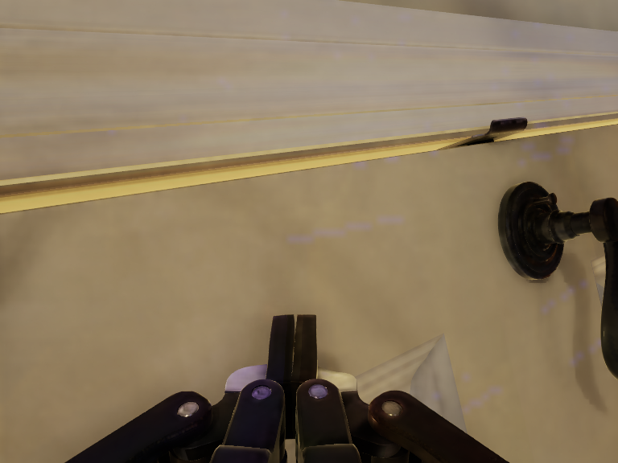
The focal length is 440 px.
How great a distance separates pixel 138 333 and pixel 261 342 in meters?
0.049

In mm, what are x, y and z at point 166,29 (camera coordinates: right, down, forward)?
(-52, -74, 161)

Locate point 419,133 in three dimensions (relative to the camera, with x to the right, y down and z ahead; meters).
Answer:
(0.060, -0.053, 0.239)

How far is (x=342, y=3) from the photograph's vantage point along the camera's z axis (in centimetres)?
20.6

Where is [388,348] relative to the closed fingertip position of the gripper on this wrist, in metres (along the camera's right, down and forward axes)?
(0.045, 0.019, 0.058)

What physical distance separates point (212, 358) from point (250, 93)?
4.27 inches

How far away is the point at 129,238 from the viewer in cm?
16.2

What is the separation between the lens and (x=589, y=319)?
0.325m

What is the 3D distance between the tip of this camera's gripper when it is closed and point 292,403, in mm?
37

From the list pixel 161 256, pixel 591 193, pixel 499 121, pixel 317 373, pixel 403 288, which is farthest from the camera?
pixel 591 193

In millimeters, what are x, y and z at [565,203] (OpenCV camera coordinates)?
(190, -21, 326)

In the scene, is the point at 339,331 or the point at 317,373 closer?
the point at 317,373

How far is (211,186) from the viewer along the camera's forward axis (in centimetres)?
18.1

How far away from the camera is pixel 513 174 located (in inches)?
11.65

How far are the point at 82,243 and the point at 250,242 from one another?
6.4 centimetres

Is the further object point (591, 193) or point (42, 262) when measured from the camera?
point (591, 193)

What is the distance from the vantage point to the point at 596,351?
0.324 meters

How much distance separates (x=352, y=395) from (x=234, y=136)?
0.359 ft

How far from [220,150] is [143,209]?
3.7cm

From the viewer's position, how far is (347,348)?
207mm

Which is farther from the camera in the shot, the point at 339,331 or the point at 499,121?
the point at 499,121

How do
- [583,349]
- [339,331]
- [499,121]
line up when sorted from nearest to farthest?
[339,331] < [499,121] < [583,349]

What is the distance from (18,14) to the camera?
13.6 cm

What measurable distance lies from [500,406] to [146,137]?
0.242m

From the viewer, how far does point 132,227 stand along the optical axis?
163 mm

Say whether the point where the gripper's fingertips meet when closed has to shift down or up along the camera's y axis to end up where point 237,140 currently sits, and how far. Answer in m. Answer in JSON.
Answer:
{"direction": "up", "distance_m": 0.077}

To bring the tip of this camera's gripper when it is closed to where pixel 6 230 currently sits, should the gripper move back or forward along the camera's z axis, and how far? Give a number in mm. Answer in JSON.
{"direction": "back", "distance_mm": 20}
